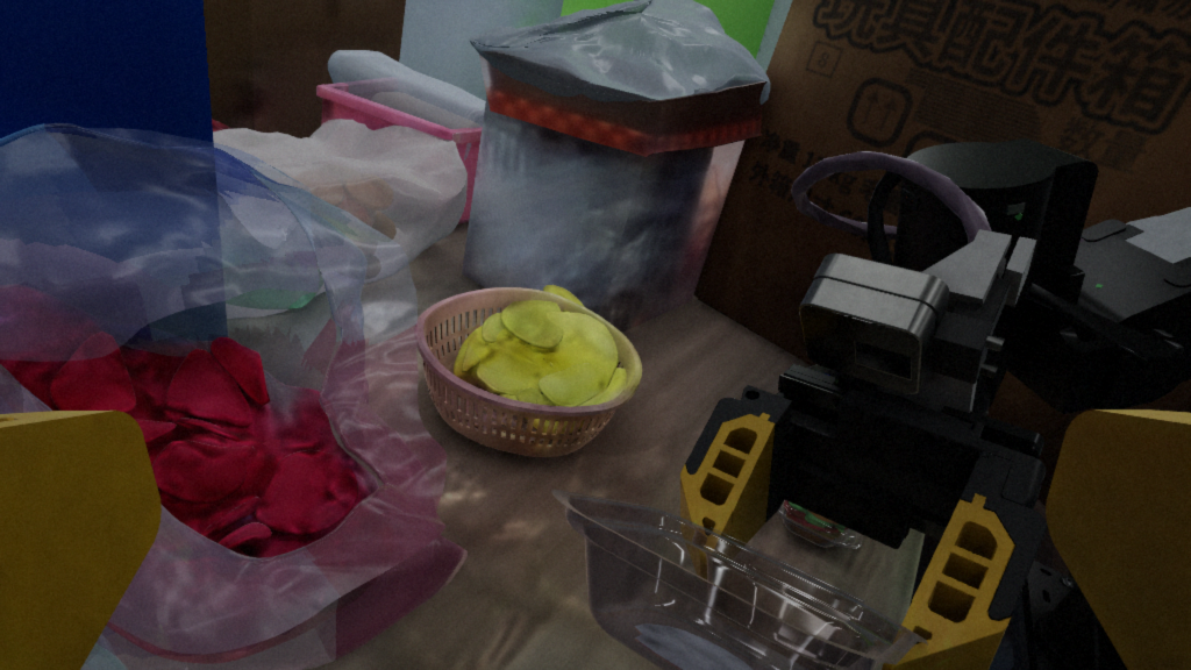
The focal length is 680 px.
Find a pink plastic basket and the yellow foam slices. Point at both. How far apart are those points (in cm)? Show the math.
Pink plastic basket: at (427, 321), depth ~ 62.9 cm
Yellow foam slices: at (529, 316), depth ~ 68.8 cm
Offset across the image ~ 8.9 cm
Depth offset = 68.8 - 62.9 = 5.9 cm
Distance = sqrt(offset across the image**2 + depth offset**2) = sqrt(8.9**2 + 5.9**2) = 10.7 cm
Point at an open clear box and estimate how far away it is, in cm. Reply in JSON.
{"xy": [734, 618], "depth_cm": 12.7}
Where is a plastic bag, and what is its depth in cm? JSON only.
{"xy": [675, 61], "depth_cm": 74.9}
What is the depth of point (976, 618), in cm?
20.9
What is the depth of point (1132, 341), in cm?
29.5
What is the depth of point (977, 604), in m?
0.211
